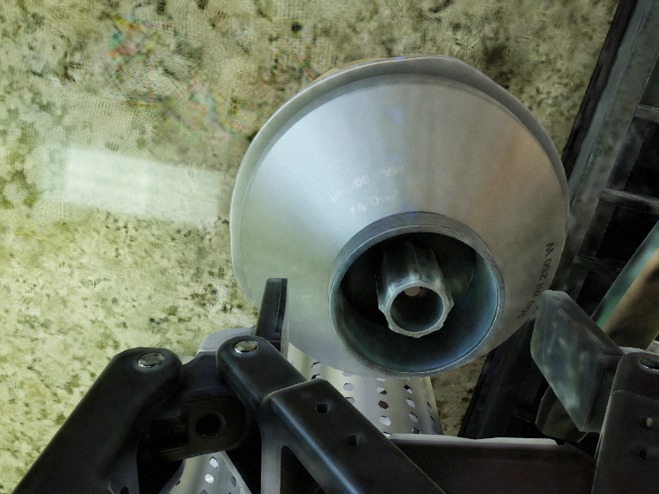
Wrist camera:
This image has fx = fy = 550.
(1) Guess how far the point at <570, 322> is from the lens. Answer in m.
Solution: ~0.141 meters.
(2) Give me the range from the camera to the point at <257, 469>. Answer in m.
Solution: ~0.112 meters.
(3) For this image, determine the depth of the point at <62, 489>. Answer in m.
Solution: ~0.076 meters.
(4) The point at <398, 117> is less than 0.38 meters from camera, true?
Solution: Yes.
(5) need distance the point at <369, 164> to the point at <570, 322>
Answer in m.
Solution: ~0.077 meters.
